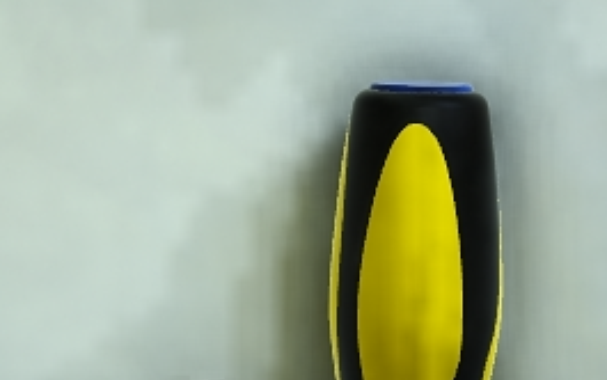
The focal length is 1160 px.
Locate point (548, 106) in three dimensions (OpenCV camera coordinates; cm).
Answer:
(4.5, -1.5, 20.7)

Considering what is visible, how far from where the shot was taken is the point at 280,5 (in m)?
0.211

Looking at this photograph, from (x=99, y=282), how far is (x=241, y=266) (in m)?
0.026

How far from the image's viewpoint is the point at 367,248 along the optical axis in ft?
0.613

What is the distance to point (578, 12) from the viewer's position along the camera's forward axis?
20.5 centimetres

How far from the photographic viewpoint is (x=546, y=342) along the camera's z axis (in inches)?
8.29

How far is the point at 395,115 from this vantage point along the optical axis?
18.5cm

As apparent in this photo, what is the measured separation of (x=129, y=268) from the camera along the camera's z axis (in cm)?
21.7

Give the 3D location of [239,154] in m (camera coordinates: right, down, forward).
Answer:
(-0.012, -0.007, 0.213)

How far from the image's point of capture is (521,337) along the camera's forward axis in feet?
0.692

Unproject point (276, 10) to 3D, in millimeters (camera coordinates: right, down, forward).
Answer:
(-5, -33, 211)

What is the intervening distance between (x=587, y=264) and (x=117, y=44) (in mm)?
95

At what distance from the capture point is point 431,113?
0.184m

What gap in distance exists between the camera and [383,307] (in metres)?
0.185
